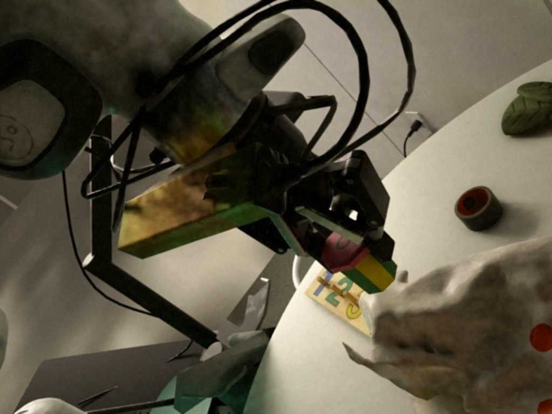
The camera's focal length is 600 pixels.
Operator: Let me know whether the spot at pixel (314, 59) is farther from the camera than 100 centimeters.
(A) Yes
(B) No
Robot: (A)
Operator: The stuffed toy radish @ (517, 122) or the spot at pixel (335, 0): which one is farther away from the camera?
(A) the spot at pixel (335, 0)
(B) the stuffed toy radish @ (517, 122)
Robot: (A)
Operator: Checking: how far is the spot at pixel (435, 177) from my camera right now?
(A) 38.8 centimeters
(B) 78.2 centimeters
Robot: (B)
